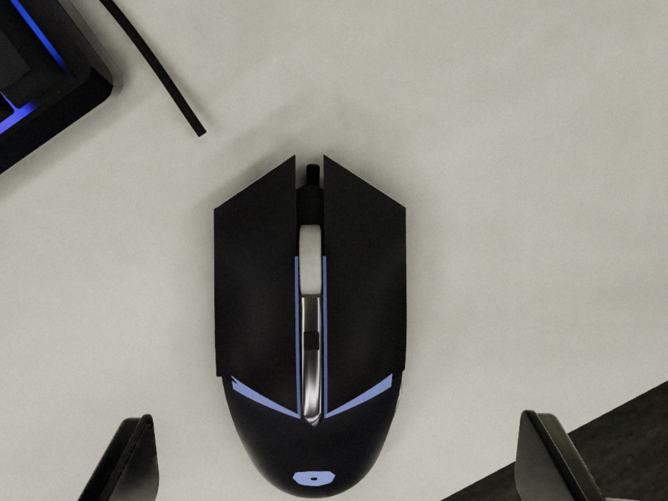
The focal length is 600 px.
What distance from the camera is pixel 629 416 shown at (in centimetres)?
109.0

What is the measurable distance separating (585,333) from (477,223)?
60 millimetres

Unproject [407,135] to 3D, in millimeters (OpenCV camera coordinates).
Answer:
(24, -38, 198)

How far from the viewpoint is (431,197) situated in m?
0.205

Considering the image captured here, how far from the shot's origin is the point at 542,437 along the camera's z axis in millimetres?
127

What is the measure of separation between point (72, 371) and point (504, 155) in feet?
0.568

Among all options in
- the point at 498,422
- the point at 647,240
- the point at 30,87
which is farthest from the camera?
the point at 498,422

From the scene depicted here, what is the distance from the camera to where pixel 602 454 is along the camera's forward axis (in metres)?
1.113

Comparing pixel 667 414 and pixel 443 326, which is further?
pixel 667 414

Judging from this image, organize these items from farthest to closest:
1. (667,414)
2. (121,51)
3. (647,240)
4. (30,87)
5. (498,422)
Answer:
(667,414) > (498,422) > (647,240) > (121,51) > (30,87)

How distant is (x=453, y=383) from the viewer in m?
0.227

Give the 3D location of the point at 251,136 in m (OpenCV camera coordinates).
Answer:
(-0.027, -0.037, 0.197)

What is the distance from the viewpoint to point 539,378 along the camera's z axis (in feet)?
0.746

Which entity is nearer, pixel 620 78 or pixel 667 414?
pixel 620 78

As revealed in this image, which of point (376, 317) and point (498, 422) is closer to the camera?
point (376, 317)

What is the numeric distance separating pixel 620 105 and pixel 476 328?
0.294 feet

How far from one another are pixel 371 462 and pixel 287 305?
0.068m

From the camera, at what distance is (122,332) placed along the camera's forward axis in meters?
0.217

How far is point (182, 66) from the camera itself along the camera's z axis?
0.624 ft

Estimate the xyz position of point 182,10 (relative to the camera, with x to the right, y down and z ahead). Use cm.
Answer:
(-4.7, -7.4, 18.5)

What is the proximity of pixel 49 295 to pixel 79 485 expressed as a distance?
81 millimetres

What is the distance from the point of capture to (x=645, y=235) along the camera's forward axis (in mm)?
211
